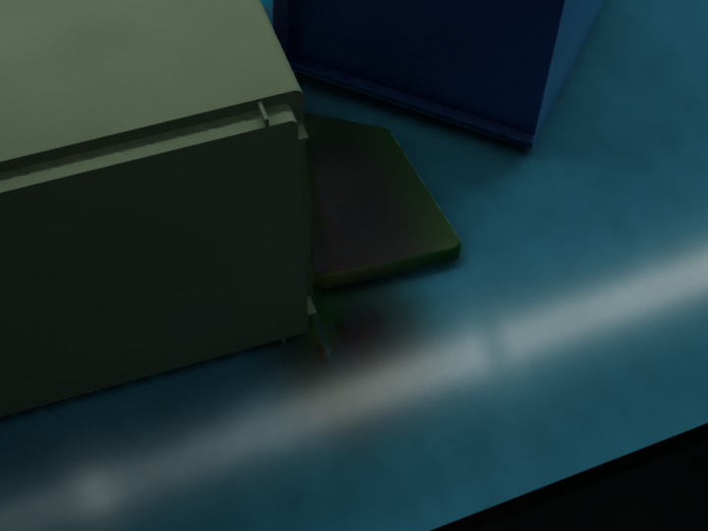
Tell me if the point at 211,167 is nearer to the camera than 2.7 meters. Answer yes or no.
Answer:
Yes.
What's the depth to the point at 5,375 in m?
Answer:
1.22 meters.
Which sits closer to the camera, the point at 296,88 or the point at 382,228, in this frame?
Answer:
The point at 296,88.
What's the distance from my viewpoint to the point at 357,68 in m?
Answer:
1.48 meters.
what depth is the point at 578,22 at
[m]
Answer:
1.45 meters.
